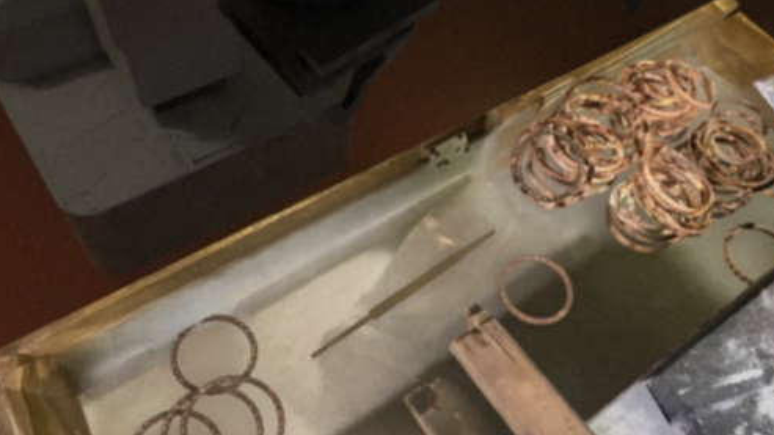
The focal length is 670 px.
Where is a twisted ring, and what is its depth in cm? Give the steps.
Location: (280, 409)
Endpoints: (180, 426), (284, 426)
Size in the image = 284 - 180 = 104 px
Actual size: about 6.2 cm
Distance from the camera = focal length * actual size / size in the image = 670 * 6.2 / 104 = 39.9 cm
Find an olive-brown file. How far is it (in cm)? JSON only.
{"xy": [459, 255], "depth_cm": 49.8}
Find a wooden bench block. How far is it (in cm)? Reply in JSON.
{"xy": [512, 391], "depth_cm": 34.6}
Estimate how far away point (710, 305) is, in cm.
51.0
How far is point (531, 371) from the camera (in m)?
0.35
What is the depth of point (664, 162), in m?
0.52
